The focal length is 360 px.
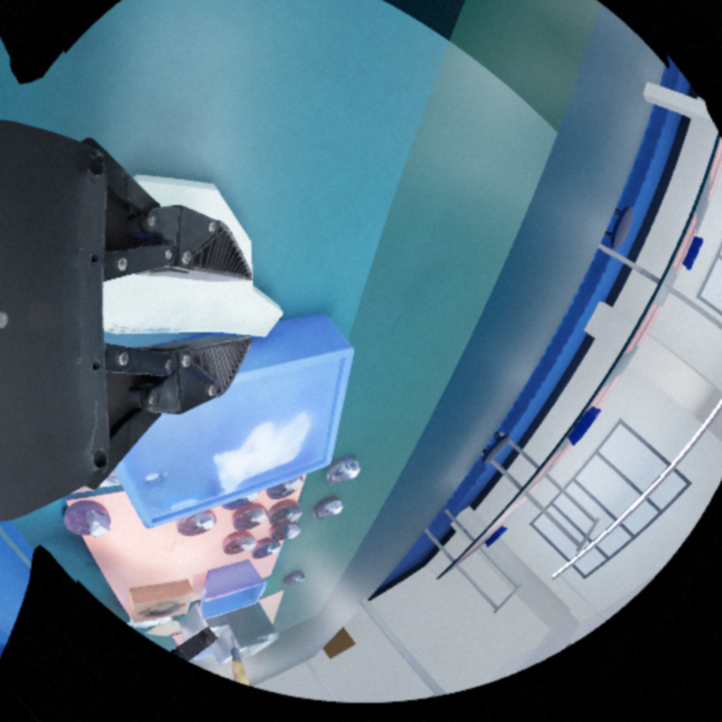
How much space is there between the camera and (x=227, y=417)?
32.4 cm

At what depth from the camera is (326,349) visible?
1.151 feet

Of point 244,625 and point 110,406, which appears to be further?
point 244,625

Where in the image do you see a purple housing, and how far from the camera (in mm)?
[96, 527], 330 mm

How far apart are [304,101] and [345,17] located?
8.8 centimetres

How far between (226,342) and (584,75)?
657 millimetres

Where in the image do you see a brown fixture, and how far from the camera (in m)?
(179, 596), 0.518 m

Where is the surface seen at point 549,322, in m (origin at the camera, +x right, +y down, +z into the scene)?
(0.479, -0.102, 0.832)

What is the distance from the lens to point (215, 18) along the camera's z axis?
0.16 m

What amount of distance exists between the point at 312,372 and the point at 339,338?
0.04 metres

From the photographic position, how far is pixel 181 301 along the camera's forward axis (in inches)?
10.01

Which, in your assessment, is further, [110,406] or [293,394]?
[293,394]

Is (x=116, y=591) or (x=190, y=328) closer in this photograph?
(x=190, y=328)

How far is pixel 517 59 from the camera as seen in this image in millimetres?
307

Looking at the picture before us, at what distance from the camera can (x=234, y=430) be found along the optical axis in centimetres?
33.8

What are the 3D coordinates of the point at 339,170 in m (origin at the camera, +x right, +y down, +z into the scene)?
(-0.021, -0.177, 0.303)

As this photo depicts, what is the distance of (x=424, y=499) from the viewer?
109.4cm

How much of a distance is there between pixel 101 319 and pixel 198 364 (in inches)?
2.81

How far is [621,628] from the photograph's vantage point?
0.031ft

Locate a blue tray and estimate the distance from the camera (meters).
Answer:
(224, 584), 0.569 meters
